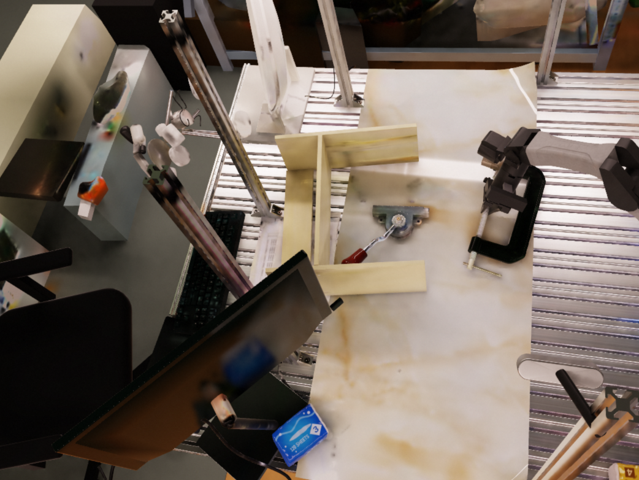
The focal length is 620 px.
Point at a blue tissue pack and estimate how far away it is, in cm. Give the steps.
Pixel: (305, 431)
Edges: (279, 451), (321, 418)
Size in pixels = √((321 − 279)² + (451 − 418)²) = 53 px
Real size ≈ 11.8 cm
Depth = focal length × real size ÷ size in pixels = 620 × 11.8 ÷ 53 = 138.0 cm
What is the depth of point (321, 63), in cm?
290.2
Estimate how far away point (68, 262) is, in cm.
189.8
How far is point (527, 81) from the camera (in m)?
1.805
